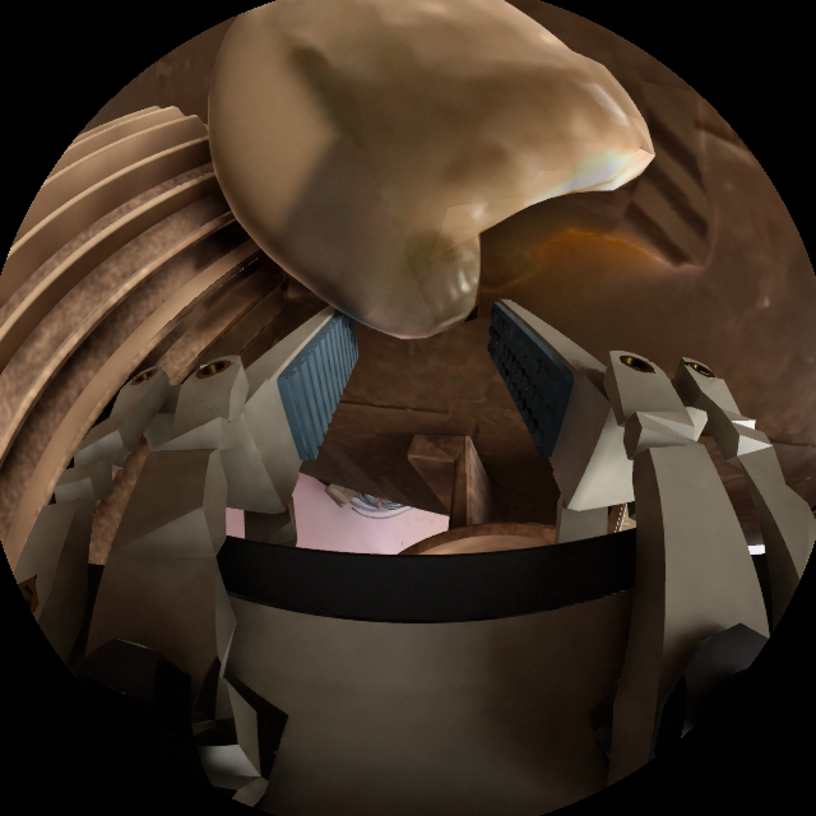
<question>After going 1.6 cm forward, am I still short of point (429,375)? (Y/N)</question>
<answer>Y</answer>
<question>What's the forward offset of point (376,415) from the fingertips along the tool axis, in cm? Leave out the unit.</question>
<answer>6</answer>
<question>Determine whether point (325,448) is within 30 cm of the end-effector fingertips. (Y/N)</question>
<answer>Y</answer>
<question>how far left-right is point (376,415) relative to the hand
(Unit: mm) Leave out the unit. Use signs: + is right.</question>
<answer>-27</answer>
